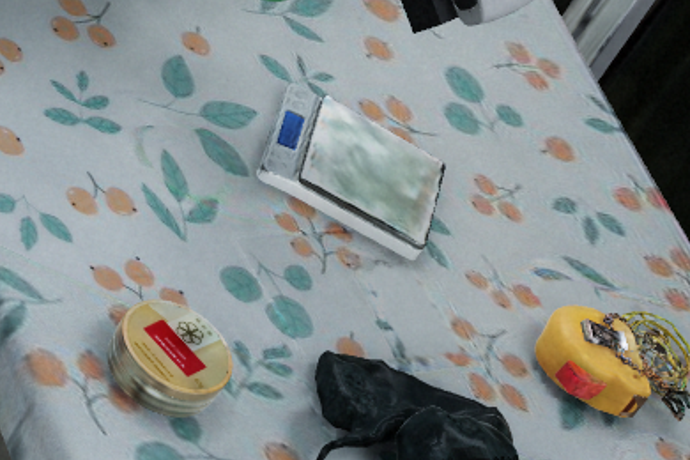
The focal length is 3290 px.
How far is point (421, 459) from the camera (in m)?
2.03
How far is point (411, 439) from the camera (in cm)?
204.3
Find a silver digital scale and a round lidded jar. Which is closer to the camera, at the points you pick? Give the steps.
Silver digital scale: pixel (393, 193), depth: about 223.5 cm
Round lidded jar: pixel (131, 390), depth: about 198.4 cm
Depths: 198.4 < 223.5
Closer: round lidded jar
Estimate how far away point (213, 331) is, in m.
2.03
